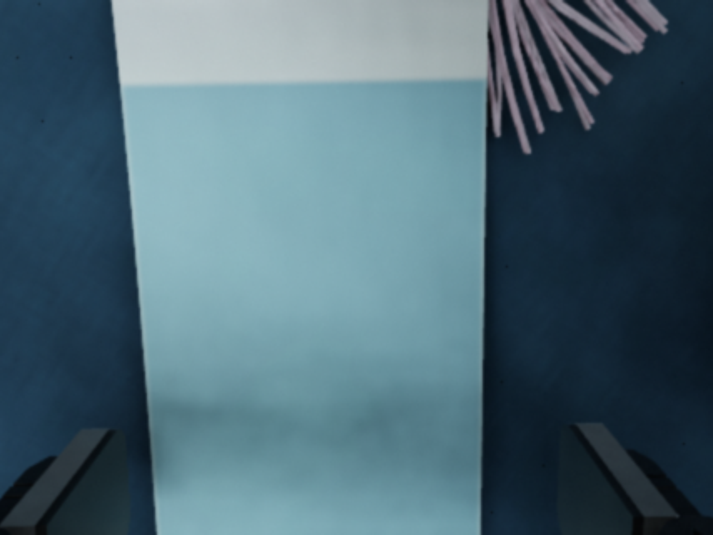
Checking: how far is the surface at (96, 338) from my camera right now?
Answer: Around 15.8 cm.
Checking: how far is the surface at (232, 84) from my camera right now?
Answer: Around 14.4 cm.
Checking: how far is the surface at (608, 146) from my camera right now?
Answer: Around 15.3 cm.
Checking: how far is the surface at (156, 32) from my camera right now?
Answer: Around 14.2 cm.
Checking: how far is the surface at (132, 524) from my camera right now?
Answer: Around 16.8 cm.
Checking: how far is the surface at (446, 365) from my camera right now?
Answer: Around 15.8 cm.
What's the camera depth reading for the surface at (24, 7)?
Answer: Around 14.3 cm.
